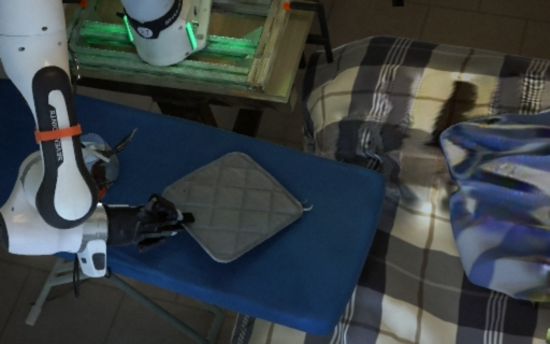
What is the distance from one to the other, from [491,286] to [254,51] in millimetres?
719

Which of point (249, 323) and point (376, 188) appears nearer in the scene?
point (376, 188)

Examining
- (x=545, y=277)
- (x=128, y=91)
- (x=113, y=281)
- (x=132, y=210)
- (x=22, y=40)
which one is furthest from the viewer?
(x=113, y=281)

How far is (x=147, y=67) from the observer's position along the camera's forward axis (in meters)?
2.113

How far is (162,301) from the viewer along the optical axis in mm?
2758

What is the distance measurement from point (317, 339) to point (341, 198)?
0.923ft

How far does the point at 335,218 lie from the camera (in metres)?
1.800

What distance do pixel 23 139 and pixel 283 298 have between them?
2.223ft

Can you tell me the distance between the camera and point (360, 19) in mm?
3136

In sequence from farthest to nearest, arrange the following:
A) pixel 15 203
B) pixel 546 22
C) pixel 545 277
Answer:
pixel 546 22 → pixel 545 277 → pixel 15 203

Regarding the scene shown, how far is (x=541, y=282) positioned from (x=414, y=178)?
0.338 meters

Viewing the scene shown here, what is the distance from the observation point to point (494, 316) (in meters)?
1.814

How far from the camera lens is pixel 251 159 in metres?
1.884

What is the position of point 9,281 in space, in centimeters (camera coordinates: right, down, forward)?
(-80.7, 33.1, 287.2)

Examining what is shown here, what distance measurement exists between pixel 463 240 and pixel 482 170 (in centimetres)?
14.7

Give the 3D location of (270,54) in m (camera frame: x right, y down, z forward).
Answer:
(-0.011, -0.258, 2.075)

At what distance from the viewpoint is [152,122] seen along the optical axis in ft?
6.486

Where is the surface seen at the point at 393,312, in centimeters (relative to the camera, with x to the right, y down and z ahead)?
(22.9, 27.1, 182.8)

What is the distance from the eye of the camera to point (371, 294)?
6.060 feet

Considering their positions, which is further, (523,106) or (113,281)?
(113,281)

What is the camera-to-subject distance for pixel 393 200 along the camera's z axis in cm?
199.4

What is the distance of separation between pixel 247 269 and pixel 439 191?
0.453 metres

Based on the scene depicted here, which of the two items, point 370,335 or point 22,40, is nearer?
point 22,40
